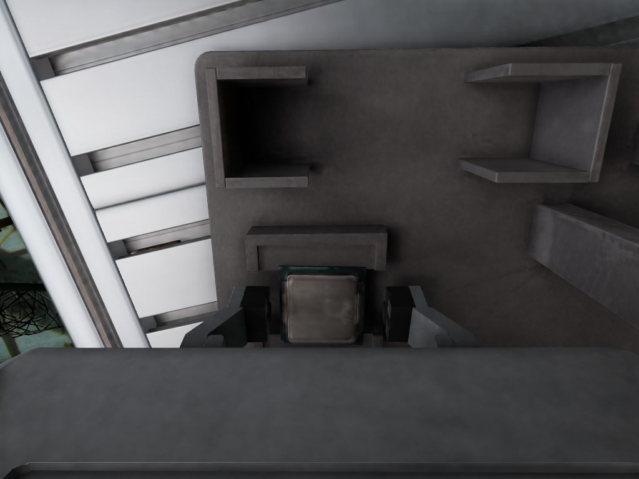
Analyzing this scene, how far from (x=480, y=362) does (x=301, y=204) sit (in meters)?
0.093

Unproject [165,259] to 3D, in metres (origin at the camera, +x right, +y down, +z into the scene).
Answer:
(-0.071, 0.009, 0.185)

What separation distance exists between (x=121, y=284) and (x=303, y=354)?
114 millimetres

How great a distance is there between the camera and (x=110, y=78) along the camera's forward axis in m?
0.162

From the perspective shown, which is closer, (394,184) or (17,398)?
(17,398)

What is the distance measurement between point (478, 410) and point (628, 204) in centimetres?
13.1

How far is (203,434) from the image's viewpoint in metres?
0.096

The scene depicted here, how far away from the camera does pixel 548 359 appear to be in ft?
0.382

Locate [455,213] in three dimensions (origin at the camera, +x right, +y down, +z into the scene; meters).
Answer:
(0.059, -0.011, 0.174)

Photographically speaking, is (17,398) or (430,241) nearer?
(17,398)

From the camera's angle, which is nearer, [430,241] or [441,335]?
[441,335]

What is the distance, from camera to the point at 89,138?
169 mm

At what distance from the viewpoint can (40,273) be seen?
0.187 m

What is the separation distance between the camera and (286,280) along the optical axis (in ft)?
0.553

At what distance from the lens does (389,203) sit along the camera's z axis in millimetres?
172

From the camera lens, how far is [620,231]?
0.432 feet

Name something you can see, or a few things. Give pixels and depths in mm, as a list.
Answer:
- cpu chip (314, 308): 170 mm

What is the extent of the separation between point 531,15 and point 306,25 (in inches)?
3.45
